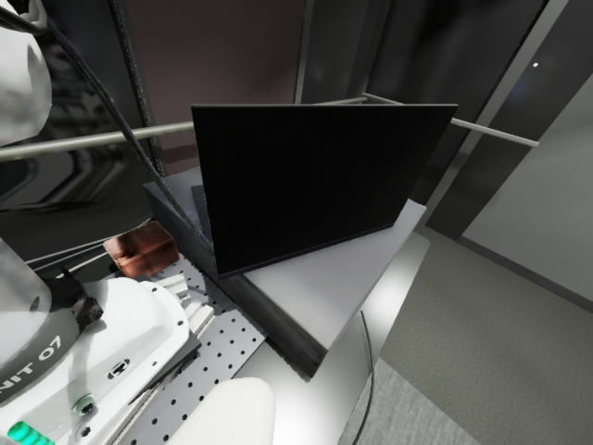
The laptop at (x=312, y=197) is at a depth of 30.9 centimeters.
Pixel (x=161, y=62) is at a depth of 92.9 centimeters.
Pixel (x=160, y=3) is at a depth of 83.8 centimeters.
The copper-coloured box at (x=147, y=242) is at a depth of 42.4 centimeters.
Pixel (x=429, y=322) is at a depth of 147.8 centimeters.
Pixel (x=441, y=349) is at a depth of 135.3 centimeters.
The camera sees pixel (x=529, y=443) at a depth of 106.6 centimeters.
